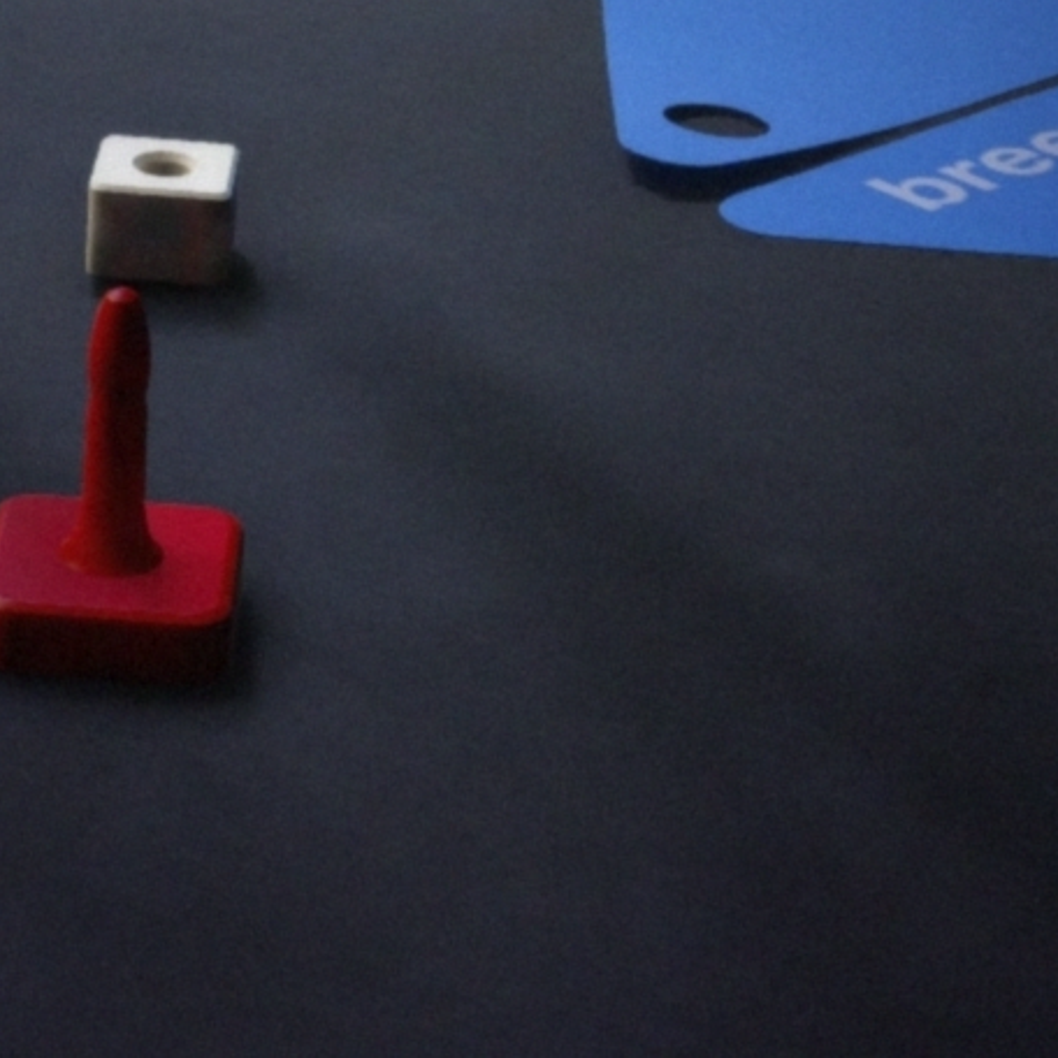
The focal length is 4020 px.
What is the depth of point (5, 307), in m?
0.47
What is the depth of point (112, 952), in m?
0.35
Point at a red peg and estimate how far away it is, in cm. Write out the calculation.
Position in the image: (156, 620)
Edge pixels: (99, 682), (132, 290)
Size in pixels = √((132 − 99)² + (682 − 290)²) = 393 px
True size ≈ 3.8 cm
Distance = focal length × true size ÷ size in pixels = 4020 × 3.8 ÷ 393 = 38.9 cm
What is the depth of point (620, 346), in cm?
47.0
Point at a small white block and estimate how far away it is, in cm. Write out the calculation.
Position in the image: (189, 226)
Edge pixels: (88, 205), (236, 217)
Size in pixels = √((236 − 88)² + (217 − 205)²) = 148 px
True size ≈ 1.8 cm
Distance = focal length × true size ÷ size in pixels = 4020 × 1.8 ÷ 148 = 48.9 cm
